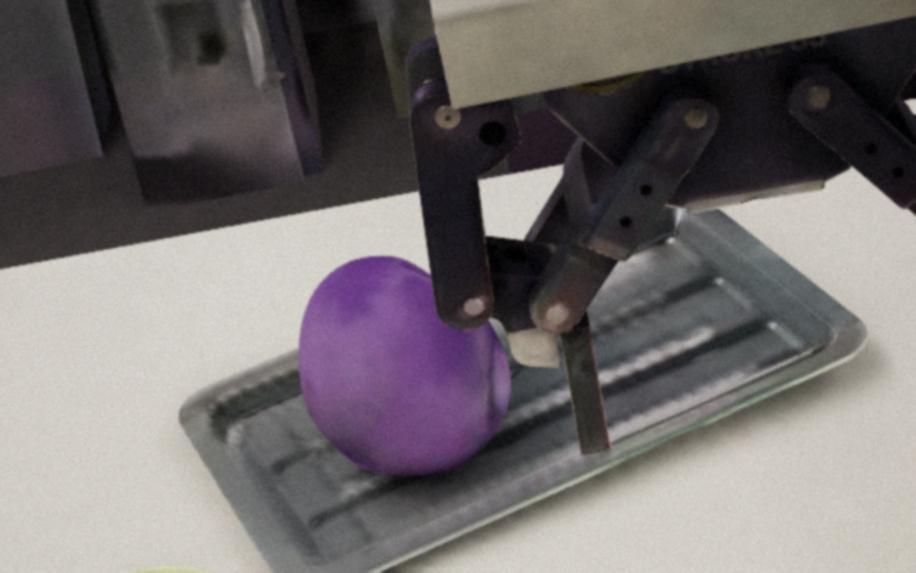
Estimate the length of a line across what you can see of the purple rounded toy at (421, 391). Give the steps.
Real size ≈ 7.9 cm
Edges: (307, 303), (487, 442)
Size in the image = √((487 − 307)² + (442 − 303)²) = 227 px
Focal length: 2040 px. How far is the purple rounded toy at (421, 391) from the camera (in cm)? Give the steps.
Distance from the camera = focal length × real size ÷ size in the image = 2040 × 7.9 ÷ 227 = 71.0 cm
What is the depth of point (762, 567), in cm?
65.4
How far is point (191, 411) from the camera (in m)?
0.766
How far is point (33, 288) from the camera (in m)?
0.893
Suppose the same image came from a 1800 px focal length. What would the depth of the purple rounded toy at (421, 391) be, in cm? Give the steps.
Distance from the camera = focal length × real size ÷ size in the image = 1800 × 7.9 ÷ 227 = 62.6 cm
